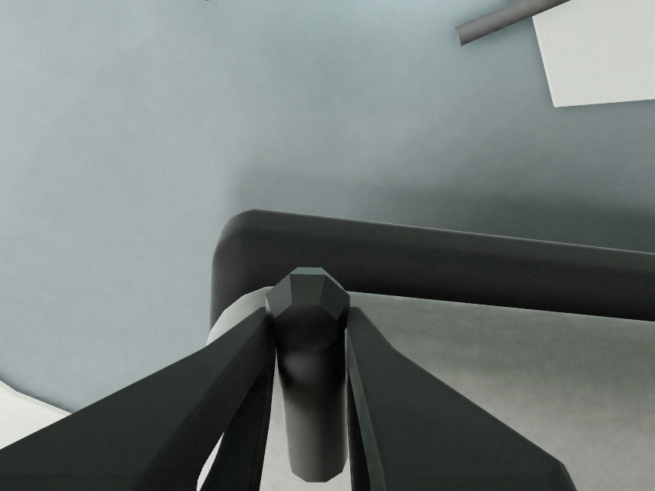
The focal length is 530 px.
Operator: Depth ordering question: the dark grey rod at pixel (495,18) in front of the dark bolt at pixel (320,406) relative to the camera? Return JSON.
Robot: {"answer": false}
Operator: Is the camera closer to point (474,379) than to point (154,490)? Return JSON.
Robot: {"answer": false}
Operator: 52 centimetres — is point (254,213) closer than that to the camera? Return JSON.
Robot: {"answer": true}
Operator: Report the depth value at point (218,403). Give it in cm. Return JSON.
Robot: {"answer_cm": 7.9}
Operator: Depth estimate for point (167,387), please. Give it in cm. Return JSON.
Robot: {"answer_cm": 7.6}
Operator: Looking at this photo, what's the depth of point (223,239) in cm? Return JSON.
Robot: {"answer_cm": 30.7}
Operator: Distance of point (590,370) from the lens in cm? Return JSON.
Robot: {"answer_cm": 24.8}
